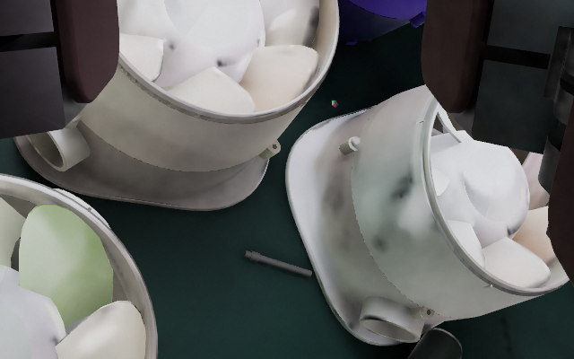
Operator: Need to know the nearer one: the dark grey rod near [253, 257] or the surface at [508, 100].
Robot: The surface at [508, 100].
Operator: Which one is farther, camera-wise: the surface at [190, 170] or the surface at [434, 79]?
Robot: I think the surface at [190, 170].
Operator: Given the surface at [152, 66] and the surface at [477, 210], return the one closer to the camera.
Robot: The surface at [152, 66] is in front.
